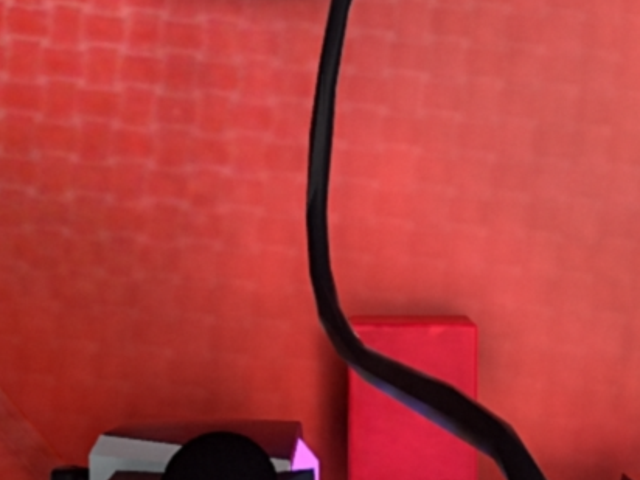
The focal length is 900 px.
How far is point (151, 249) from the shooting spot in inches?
7.43

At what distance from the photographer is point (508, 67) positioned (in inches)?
7.25

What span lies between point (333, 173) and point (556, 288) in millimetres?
52

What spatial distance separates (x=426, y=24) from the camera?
185 mm

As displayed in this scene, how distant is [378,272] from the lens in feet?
0.613

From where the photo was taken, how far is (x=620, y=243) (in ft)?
0.606

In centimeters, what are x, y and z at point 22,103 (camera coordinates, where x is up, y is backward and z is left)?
(2.8, -18.9, 6.1)

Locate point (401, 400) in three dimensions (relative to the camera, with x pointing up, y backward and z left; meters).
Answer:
(-0.018, -0.105, -0.009)

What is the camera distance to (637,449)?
186mm

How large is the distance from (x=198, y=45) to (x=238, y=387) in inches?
2.79

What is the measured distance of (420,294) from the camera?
187mm

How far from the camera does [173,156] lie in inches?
7.39

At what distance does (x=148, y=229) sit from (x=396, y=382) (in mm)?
97

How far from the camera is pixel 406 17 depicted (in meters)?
0.185

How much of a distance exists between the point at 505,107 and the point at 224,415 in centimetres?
8.6

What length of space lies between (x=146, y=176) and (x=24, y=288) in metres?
0.034

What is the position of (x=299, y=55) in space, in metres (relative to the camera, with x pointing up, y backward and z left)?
(0.038, -0.186, 0.004)

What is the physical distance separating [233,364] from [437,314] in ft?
0.142
